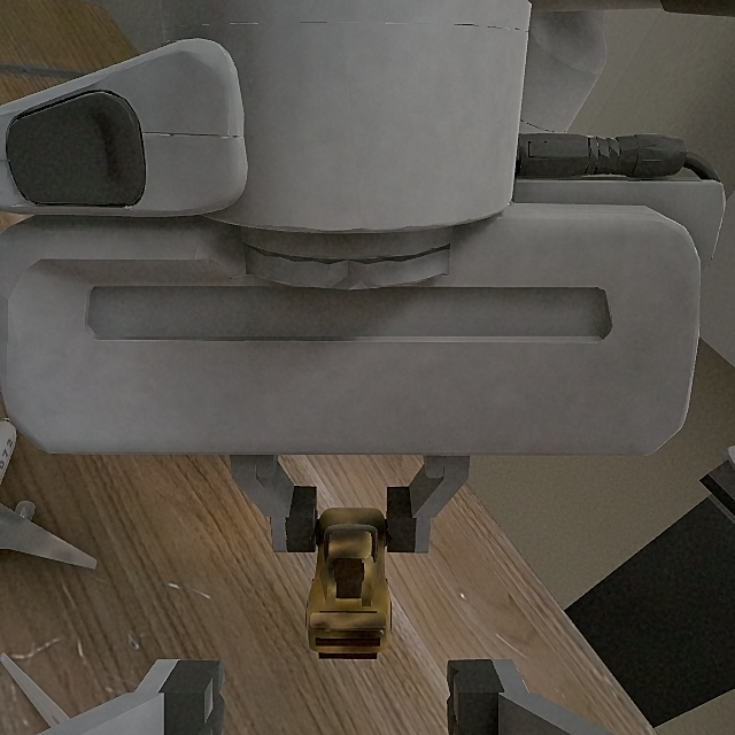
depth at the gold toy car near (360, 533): 20.4 centimetres.
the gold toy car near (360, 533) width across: 2.3 centimetres.
